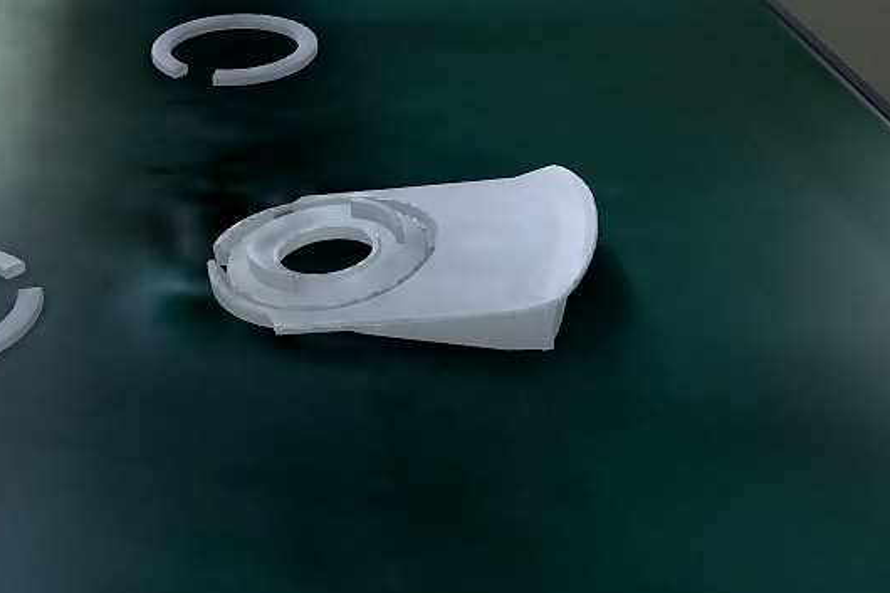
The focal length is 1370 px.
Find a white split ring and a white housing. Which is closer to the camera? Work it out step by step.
White split ring: pixel (286, 27), depth ≈ 43.8 cm
White housing: pixel (484, 241), depth ≈ 29.9 cm
Depths: 29.9 < 43.8
Answer: white housing
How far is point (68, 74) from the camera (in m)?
0.424
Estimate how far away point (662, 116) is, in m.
0.378
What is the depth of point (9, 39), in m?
0.451
